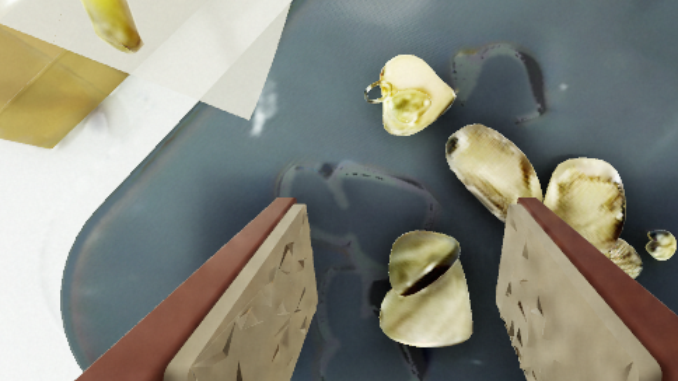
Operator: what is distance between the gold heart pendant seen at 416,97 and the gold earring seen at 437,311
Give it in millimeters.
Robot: 56 mm
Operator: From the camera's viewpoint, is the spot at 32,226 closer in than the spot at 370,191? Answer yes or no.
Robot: no
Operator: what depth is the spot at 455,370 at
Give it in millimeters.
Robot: 84 mm
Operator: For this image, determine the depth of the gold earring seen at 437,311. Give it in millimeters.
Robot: 83 mm
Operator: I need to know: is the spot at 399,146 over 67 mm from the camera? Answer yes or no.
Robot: yes
